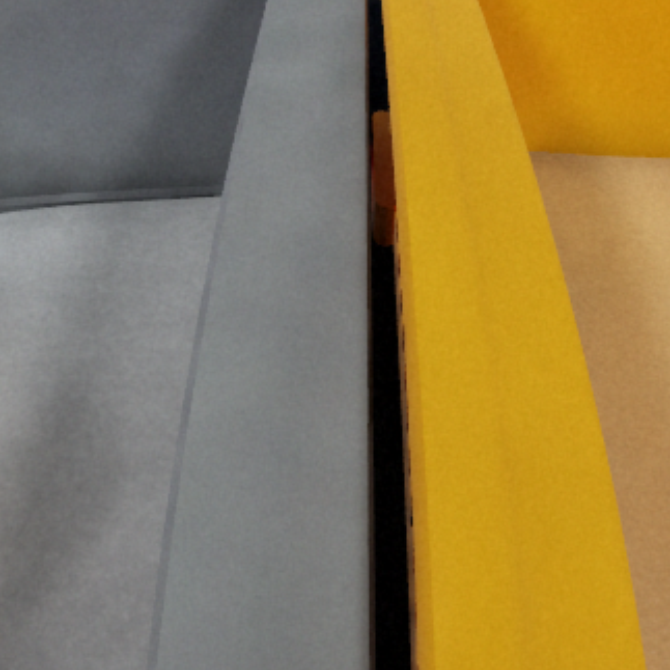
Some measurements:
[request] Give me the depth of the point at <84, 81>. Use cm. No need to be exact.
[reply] Approx. 22cm.
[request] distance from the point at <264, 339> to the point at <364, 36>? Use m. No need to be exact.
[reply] Approx. 0.05m.
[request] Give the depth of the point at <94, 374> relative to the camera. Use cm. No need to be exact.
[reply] Approx. 20cm.
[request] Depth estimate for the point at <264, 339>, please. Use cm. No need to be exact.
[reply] Approx. 6cm.
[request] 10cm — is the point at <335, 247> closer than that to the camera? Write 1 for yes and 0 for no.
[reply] 1
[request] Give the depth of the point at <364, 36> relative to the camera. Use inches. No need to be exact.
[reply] Approx. 4in.
